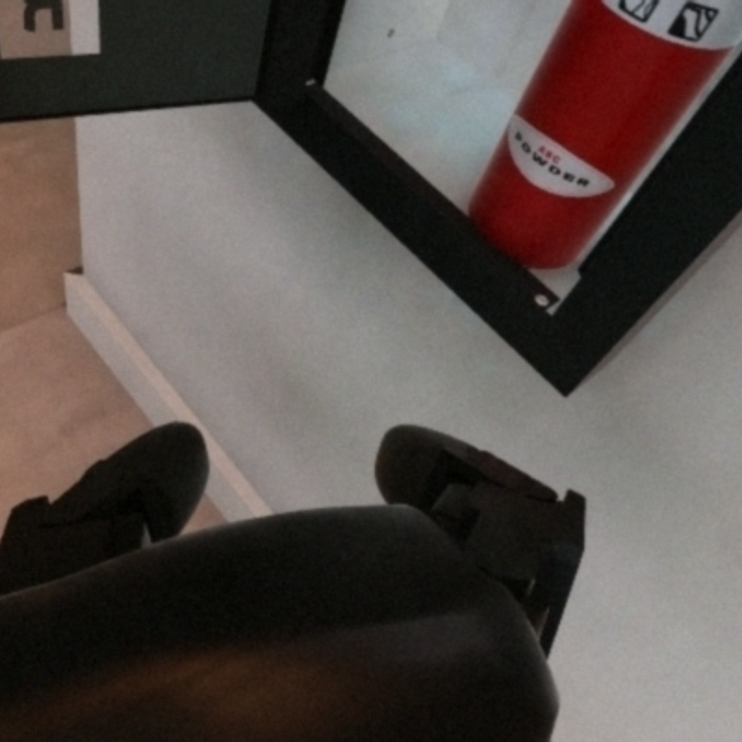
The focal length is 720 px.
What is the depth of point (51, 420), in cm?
106.4
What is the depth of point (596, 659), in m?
0.57
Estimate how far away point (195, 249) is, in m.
0.78
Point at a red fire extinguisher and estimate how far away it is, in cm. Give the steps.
Position in the image: (561, 193)
Edges: (541, 56), (662, 145)
Span in pixels = √((662 - 541)² + (145 - 56)²) = 150 px
Actual span ≈ 7.4 cm
Distance from the camera = focal length · actual span / span in pixels = 720 · 7.4 / 150 = 35.5 cm
